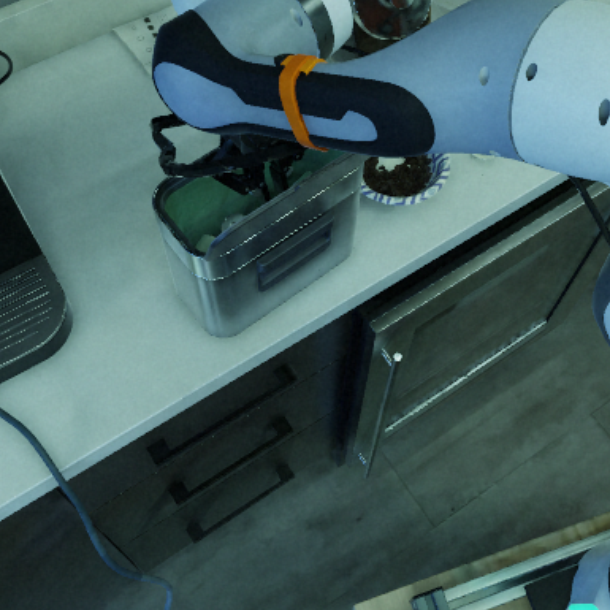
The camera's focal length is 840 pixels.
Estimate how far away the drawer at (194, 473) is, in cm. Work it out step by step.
Real span ~ 44.3 cm
Edges: (103, 531), (343, 381)
Span in the image = sqrt((343 - 103)**2 + (531 - 381)**2) = 283 px
Distance from the camera = focal length * real span / span in the image = 840 * 44.3 / 283 = 131.5 cm
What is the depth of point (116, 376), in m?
1.04
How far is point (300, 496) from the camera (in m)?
1.81
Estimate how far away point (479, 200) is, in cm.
119.5
